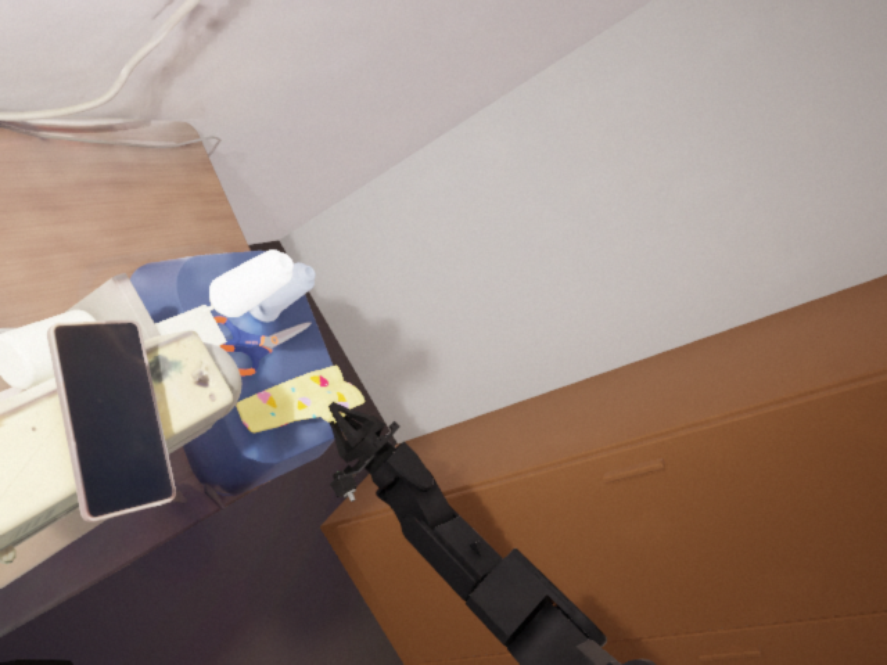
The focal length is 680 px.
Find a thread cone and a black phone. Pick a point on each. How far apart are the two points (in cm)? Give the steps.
Thread cone: pixel (259, 273), depth: about 73.5 cm
Black phone: pixel (100, 395), depth: about 58.6 cm
Difference across the image: about 15.2 cm
Depth difference = 73.5 - 58.6 = 14.9 cm
Total distance = sqrt(difference across the image^2 + depth difference^2) = sqrt(15.2^2 + 14.9^2) = 21.3 cm
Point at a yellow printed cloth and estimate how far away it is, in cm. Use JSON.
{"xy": [270, 412], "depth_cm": 99.8}
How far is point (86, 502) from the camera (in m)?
0.550
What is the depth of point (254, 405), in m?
0.984
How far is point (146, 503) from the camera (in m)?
0.585
